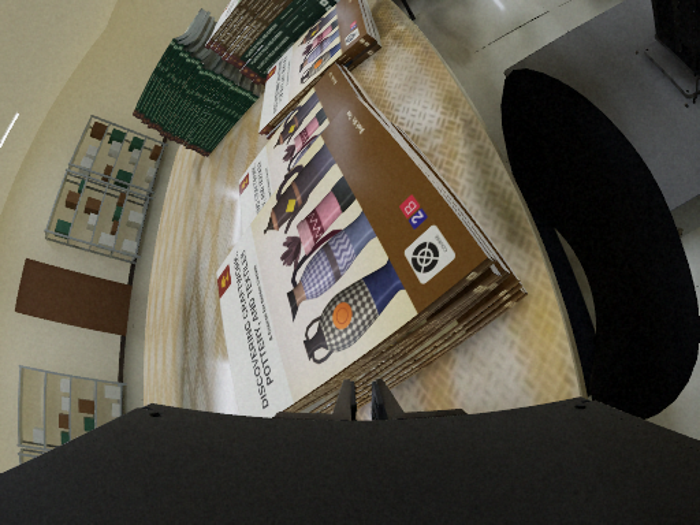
What depth would a depth sensor at the camera report for the spot at pixel (644,259)? In cm, please.
About 23.6 centimeters
Would you say the spot at pixel (603,443) is behind the schoolbook at pixel (237,64), depth-wise, from the camera's view? Return a boolean.
False
Depth reading at the spot at pixel (250,283)? In cm, please.
About 34.0 centimeters
distance camera the spot at pixel (390,134)
In cm, please.
About 24.7 centimeters
What's the distance to the spot at pixel (643,41) from the camera position? In cm, please.
About 46.8 centimeters
